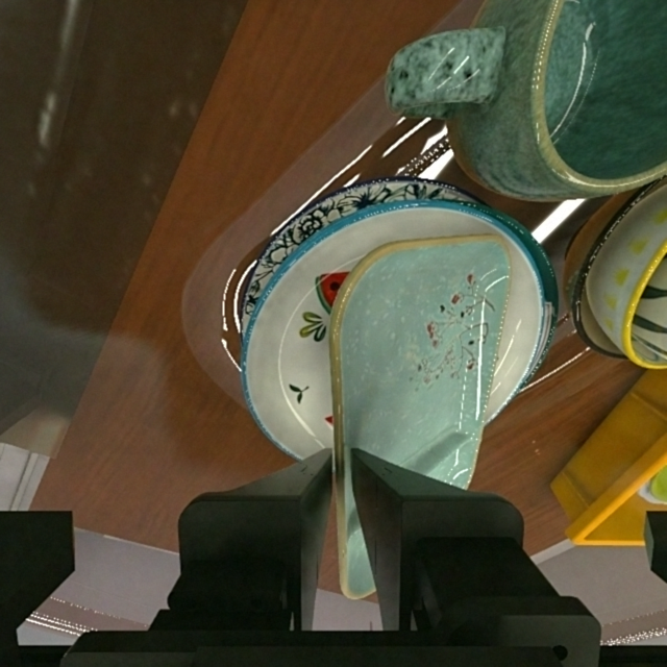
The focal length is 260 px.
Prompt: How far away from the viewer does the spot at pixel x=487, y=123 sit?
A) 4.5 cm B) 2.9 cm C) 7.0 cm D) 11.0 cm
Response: D

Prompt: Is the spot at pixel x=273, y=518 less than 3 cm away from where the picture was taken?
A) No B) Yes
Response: A

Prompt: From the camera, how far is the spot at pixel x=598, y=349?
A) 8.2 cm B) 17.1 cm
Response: B

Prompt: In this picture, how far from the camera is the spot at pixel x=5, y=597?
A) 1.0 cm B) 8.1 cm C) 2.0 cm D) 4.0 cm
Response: D

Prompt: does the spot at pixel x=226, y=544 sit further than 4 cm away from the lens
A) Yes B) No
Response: A

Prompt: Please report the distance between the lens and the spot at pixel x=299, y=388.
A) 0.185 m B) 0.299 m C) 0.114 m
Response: A

